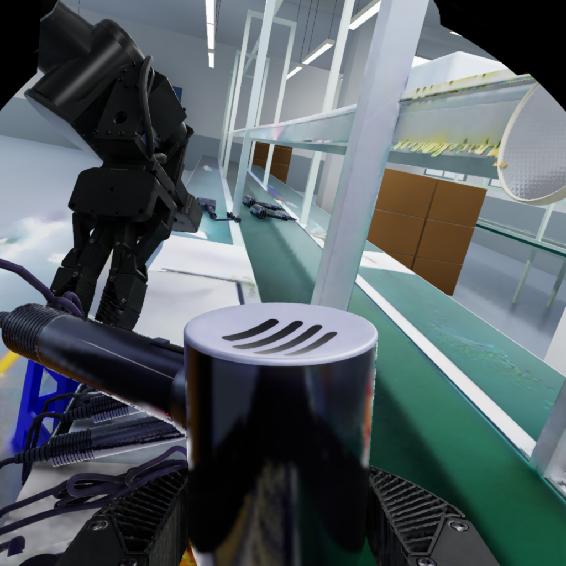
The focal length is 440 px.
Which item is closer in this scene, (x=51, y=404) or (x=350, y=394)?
(x=350, y=394)

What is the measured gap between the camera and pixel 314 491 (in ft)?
0.448

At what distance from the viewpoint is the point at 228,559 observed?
144 millimetres

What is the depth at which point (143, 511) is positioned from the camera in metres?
0.149

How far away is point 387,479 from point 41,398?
1.565 m

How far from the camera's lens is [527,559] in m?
0.508

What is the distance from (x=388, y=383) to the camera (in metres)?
0.860

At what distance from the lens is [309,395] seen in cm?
12.9

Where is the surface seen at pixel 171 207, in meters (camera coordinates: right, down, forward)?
(-0.111, -0.075, 0.434)

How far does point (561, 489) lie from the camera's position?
0.631m

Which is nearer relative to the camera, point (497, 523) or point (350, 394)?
point (350, 394)

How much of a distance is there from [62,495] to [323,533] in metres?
0.387

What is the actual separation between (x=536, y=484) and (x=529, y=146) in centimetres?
59.1

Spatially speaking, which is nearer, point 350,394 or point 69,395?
point 350,394

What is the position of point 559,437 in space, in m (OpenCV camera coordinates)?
(0.401, 0.224, 0.634)

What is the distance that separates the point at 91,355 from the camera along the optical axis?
0.691 ft

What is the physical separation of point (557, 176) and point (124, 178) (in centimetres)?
34.0
